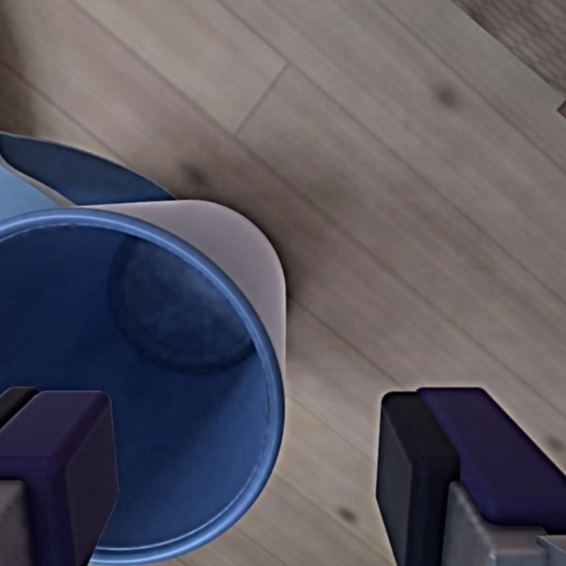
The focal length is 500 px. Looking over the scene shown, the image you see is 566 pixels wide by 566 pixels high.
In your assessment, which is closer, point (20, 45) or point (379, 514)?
point (20, 45)

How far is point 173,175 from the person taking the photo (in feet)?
0.62

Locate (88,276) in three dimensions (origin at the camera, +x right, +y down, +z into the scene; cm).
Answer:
(-6.6, -0.2, 17.0)

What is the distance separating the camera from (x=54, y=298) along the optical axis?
0.15m

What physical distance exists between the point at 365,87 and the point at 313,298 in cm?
7.9

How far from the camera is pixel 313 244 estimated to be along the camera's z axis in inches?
7.61

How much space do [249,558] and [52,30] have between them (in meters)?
0.23

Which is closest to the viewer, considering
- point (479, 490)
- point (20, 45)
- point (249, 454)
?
point (479, 490)

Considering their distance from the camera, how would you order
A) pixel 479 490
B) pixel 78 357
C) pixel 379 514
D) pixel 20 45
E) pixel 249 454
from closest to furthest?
pixel 479 490
pixel 249 454
pixel 78 357
pixel 20 45
pixel 379 514

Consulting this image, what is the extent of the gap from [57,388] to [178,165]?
0.09m

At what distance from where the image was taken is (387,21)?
0.17m

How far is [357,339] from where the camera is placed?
0.659ft

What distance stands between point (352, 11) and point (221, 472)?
15.3 cm

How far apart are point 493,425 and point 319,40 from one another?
150mm

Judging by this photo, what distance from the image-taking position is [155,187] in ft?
0.57

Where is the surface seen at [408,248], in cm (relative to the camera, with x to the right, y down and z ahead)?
(4.7, -1.3, 19.1)

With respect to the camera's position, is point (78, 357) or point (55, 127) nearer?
point (78, 357)

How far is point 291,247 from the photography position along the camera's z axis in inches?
7.64

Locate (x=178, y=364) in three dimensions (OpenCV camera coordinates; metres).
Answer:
(-0.041, 0.033, 0.199)

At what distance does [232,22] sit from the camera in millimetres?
177

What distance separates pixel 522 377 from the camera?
200 mm

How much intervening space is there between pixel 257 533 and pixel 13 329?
0.15 metres

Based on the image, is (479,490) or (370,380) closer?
(479,490)
